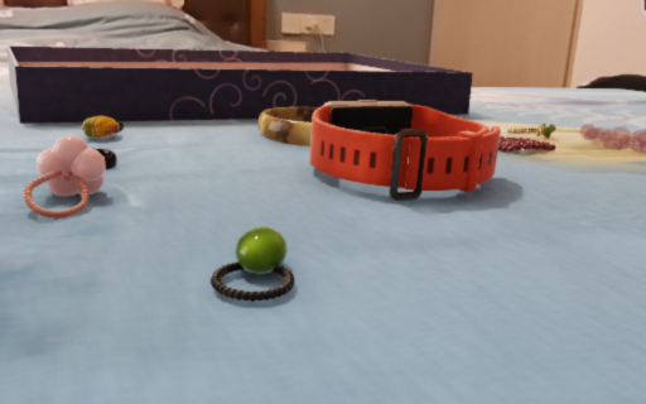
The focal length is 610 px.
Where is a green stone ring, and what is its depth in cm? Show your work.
Position in the image: (263, 244)
Edge pixels: (212, 275), (285, 258)
Size in the image = √((285 - 212)² + (275 - 258)²) = 75 px
True size ≈ 1.9 cm
Distance from the camera = focal length · true size / size in the image = 610 · 1.9 / 75 = 15.5 cm
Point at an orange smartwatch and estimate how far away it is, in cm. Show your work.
Position in the image: (377, 149)
Edge pixels: (311, 128), (493, 174)
Size in the image = √((493 - 311)² + (174 - 128)²) = 188 px
True size ≈ 7.3 cm
Distance from the camera = focal length · true size / size in the image = 610 · 7.3 / 188 = 23.7 cm
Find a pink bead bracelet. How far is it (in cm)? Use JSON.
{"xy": [599, 135], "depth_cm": 35.2}
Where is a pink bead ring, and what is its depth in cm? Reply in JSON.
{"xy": [75, 164], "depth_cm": 19.4}
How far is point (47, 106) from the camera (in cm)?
32.3
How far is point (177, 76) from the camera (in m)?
0.35
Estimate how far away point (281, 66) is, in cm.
57.4
